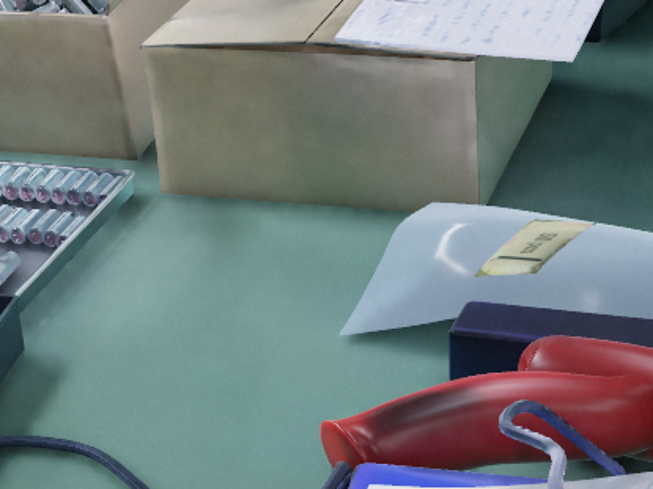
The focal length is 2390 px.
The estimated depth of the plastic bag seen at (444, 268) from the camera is one hundred seventy-one centimetres.
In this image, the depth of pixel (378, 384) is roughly one hundred sixty-one centimetres.
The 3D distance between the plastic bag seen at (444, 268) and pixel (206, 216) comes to twenty-six centimetres.
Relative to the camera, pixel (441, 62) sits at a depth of one hundred eighty-three centimetres.
